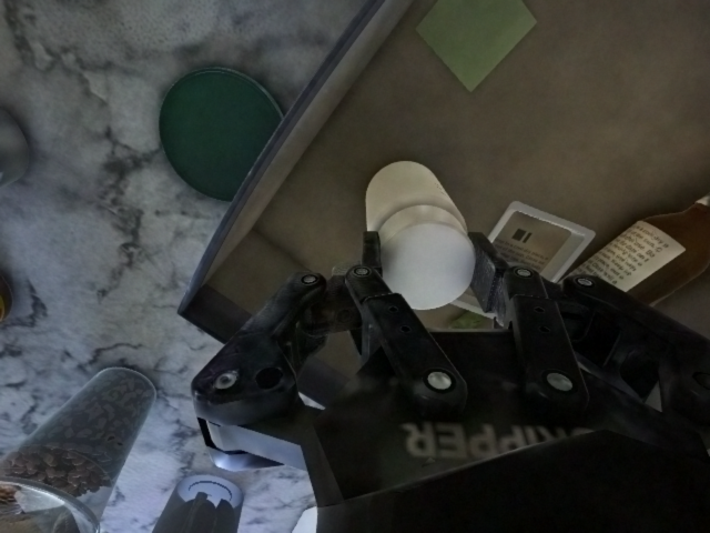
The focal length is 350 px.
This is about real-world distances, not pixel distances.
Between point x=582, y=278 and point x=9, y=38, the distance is 34.3cm.
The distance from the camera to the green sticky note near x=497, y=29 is 21.0cm.
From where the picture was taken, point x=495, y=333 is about 10.0cm away.
